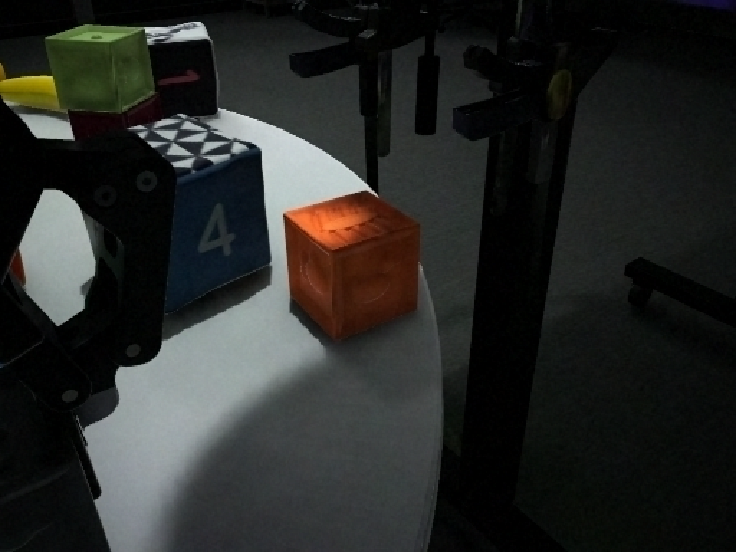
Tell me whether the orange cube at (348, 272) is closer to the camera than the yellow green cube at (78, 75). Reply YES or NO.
YES
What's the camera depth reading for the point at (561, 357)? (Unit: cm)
150.4cm
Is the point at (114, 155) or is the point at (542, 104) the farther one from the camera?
The point at (542, 104)
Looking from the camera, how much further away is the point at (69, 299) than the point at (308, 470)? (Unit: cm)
11.2cm
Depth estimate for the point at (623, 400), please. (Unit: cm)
137.6cm
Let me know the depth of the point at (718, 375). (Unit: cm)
143.9cm
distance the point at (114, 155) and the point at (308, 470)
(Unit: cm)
16.0cm
